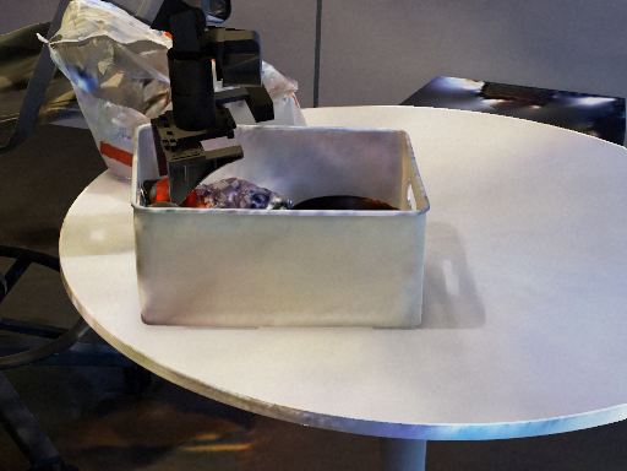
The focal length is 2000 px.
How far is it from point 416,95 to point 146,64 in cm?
160.9

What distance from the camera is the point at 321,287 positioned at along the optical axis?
2.570m

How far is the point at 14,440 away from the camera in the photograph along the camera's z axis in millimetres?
3573

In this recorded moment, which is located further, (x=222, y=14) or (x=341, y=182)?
(x=222, y=14)

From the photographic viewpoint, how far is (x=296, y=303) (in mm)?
2578

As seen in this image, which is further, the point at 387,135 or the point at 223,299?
the point at 387,135

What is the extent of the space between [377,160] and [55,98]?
848mm

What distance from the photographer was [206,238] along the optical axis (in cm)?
253.0

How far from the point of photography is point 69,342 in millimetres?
3595

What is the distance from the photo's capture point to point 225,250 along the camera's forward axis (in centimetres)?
253.9

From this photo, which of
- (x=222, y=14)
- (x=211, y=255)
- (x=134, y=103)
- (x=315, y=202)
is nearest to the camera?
(x=211, y=255)

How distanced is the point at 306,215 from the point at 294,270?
81 millimetres

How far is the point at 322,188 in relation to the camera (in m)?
2.814

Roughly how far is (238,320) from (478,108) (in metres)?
2.066

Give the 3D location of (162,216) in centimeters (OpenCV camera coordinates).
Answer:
(-19.0, -2.4, 251.2)

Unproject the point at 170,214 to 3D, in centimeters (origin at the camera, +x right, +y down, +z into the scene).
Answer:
(-17.9, -2.7, 251.1)

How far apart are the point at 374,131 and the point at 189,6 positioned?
1.238 ft

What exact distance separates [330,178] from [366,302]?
0.928 feet

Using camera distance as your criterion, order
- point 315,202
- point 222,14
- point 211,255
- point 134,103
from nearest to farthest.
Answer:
point 211,255
point 315,202
point 134,103
point 222,14

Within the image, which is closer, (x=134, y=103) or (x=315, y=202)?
(x=315, y=202)

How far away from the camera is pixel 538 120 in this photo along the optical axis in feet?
14.780

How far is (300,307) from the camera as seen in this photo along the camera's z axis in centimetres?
258.1

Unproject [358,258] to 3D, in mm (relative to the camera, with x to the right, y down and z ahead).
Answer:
(57, 29, 2555)
